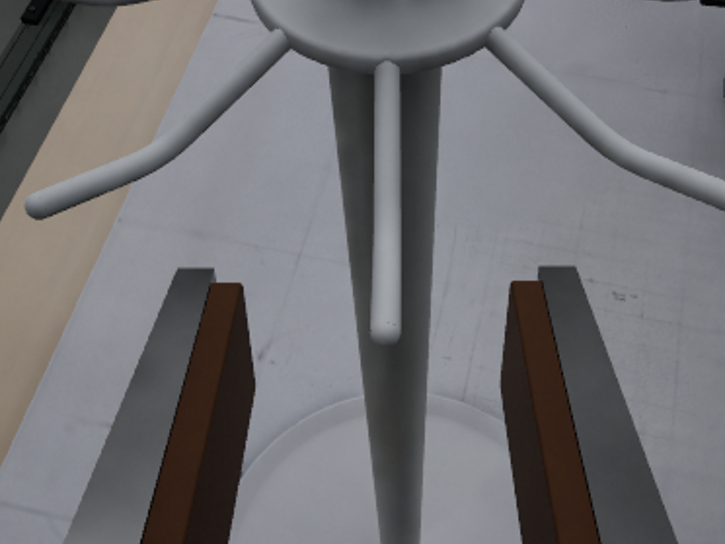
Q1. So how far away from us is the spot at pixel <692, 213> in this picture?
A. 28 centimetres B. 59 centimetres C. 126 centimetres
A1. B

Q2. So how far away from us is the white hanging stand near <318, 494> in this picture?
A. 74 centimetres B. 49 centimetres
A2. B

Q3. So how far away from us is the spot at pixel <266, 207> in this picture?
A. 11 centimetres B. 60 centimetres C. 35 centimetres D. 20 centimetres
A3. B

